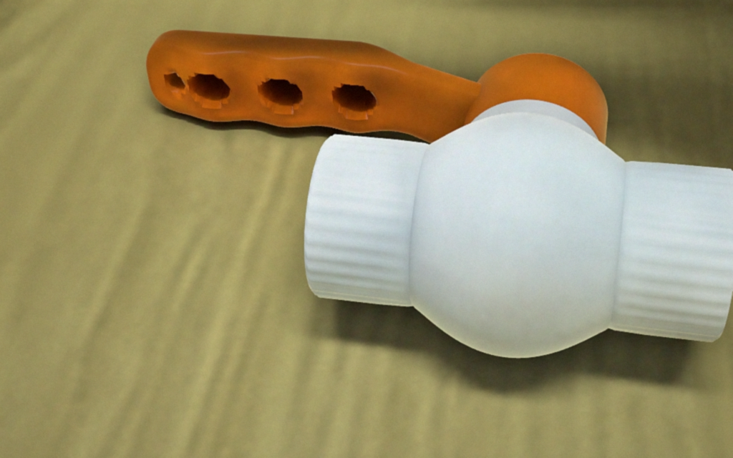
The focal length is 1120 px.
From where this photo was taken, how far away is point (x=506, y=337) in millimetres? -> 183 millimetres
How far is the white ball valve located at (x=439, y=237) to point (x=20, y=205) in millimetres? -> 99 millimetres
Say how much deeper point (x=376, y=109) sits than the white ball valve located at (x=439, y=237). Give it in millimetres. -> 50 millimetres
